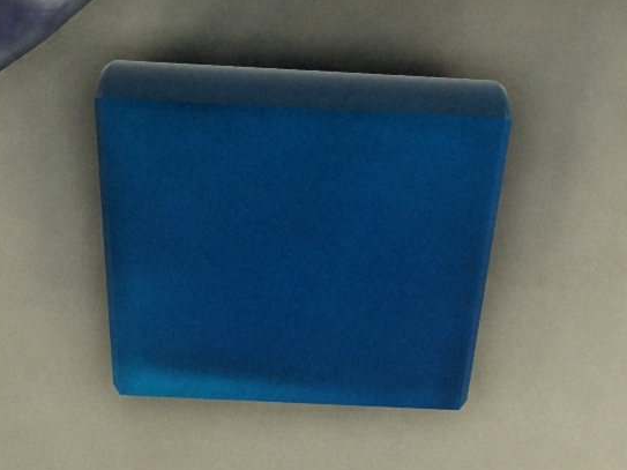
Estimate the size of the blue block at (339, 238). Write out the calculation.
Actual span ≈ 2.8 cm
Edge pixels: (102, 226), (491, 247)
Span in the image = √((491 - 102)² + (247 - 226)²) = 390 px
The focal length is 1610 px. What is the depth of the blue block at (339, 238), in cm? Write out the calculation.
Depth = focal length × actual span / span in the image = 1610 × 2.8 / 390 = 11.6 cm
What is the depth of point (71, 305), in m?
0.140
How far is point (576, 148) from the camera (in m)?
0.131
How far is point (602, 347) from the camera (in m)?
0.143
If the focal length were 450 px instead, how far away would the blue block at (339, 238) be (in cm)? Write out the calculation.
Depth = focal length × actual span / span in the image = 450 × 2.8 / 390 = 3.2 cm
